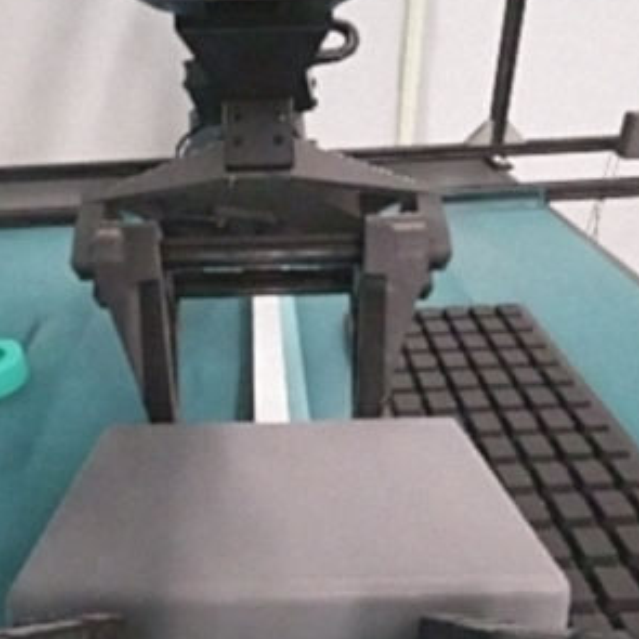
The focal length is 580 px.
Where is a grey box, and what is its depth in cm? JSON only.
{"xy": [399, 527], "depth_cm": 15.2}
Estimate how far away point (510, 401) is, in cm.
32.6
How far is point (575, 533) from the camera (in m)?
0.250
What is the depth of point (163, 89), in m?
0.954
